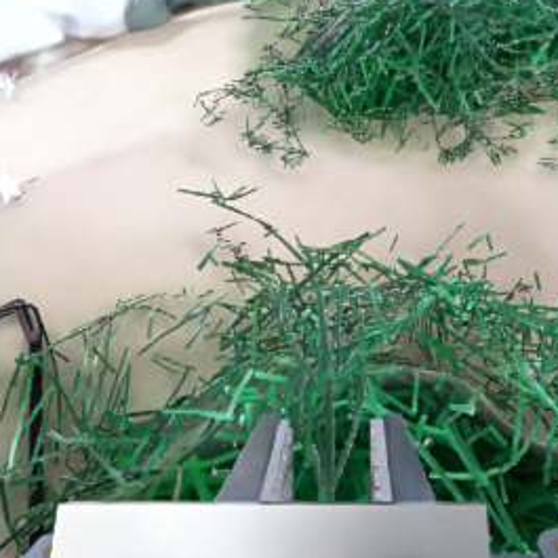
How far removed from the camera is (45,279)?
398 mm

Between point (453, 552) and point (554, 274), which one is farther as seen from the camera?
point (554, 274)

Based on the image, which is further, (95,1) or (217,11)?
(217,11)

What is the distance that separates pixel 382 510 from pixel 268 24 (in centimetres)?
54.9

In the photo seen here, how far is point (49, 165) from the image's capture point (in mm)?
454

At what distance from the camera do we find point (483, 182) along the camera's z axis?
41.2cm

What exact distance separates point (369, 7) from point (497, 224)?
8.85 inches

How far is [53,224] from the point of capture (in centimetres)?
42.2

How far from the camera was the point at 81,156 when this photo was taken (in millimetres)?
456

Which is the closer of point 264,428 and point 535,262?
point 264,428

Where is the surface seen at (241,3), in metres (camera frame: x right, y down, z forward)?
(-0.036, -0.253, 0.559)

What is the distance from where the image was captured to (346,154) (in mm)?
437

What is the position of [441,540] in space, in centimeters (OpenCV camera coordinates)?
(1.0, 1.6, 4.2)

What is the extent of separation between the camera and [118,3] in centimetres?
52.5

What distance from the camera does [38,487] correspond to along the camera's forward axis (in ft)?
1.059

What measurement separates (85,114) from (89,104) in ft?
0.040

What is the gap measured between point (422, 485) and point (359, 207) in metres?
0.292
